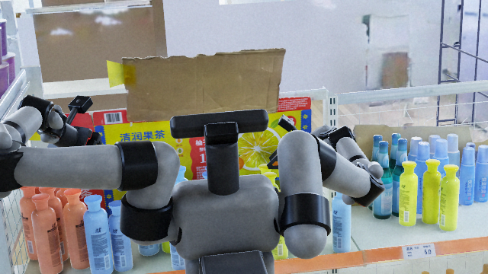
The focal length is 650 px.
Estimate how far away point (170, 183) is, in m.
1.16
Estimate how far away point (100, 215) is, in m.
1.65
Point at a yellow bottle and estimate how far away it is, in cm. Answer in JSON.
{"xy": [453, 188], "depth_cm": 181.7}
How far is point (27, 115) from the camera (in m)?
1.27
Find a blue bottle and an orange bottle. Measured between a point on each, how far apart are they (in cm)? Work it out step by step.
Blue bottle: pixel (344, 233), depth ≈ 174.2 cm
Orange bottle: pixel (52, 266), depth ≈ 171.5 cm
Offset across the image ≈ 77.6 cm
Depth offset = 174.2 - 171.5 = 2.7 cm
Total distance = √(offset across the image² + depth offset²) = √(77.6² + 2.7²) = 77.6 cm
